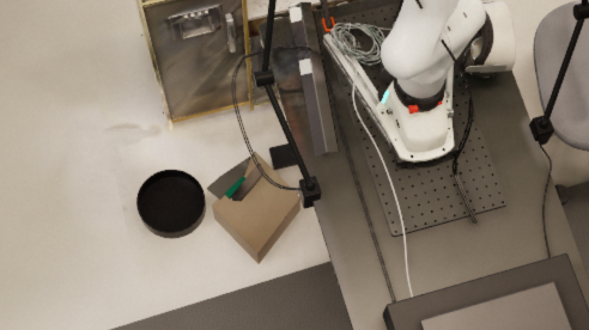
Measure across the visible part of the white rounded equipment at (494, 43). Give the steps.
Physical span ≈ 17.8 cm
Edges: (488, 72), (505, 2)
Span in pixels = √((505 - 488)² + (72 - 2)²) = 72 px
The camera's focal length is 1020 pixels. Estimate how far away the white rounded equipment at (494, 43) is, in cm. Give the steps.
Distance = focal length · physical span / span in pixels = 1020 · 17.8 / 72 = 252.2 cm
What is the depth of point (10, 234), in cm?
312.3
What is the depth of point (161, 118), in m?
3.261
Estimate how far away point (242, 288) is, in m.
3.120
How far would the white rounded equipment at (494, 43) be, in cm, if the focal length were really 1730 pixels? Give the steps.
Distance = focal length · physical span / span in pixels = 1730 · 17.8 / 72 = 427.7 cm
